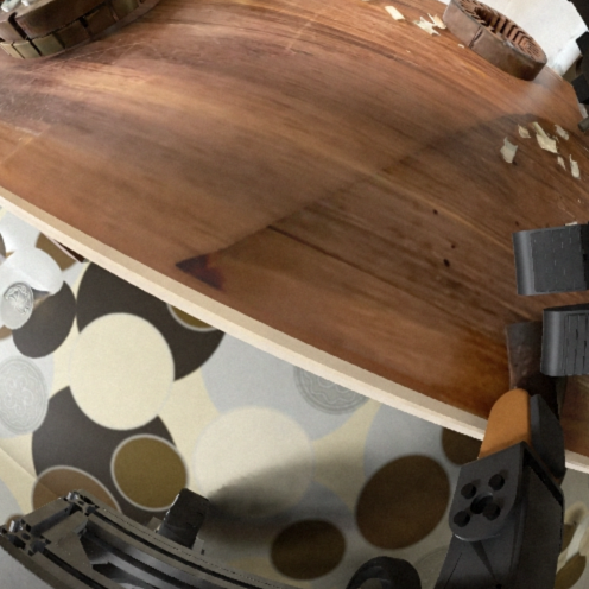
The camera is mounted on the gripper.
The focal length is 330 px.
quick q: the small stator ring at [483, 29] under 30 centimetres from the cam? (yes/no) yes
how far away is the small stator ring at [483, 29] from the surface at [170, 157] 22.8 centimetres
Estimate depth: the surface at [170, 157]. 10.9 centimetres
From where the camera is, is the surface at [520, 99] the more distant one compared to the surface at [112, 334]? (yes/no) no
